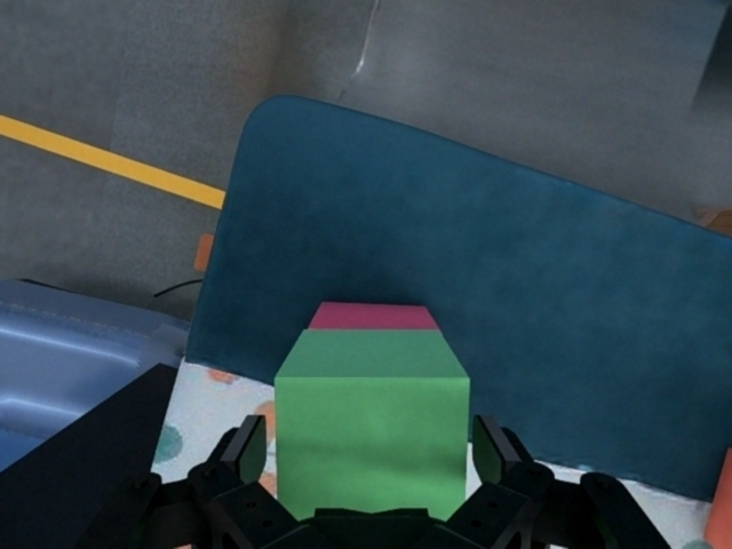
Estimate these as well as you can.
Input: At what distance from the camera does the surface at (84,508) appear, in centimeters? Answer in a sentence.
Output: The depth of the surface at (84,508) is 42.0 centimeters.
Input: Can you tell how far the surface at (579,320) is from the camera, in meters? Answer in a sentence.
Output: The surface at (579,320) sits 0.295 meters from the camera.
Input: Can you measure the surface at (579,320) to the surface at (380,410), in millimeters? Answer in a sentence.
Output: The distance from the surface at (579,320) to the surface at (380,410) is 198 millimeters.
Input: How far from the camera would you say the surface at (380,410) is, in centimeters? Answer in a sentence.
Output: From the lens, the surface at (380,410) is about 15.6 centimeters away.
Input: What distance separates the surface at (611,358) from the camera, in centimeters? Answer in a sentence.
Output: The distance between the lens and the surface at (611,358) is 29.8 centimeters.
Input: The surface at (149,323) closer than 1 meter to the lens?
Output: yes
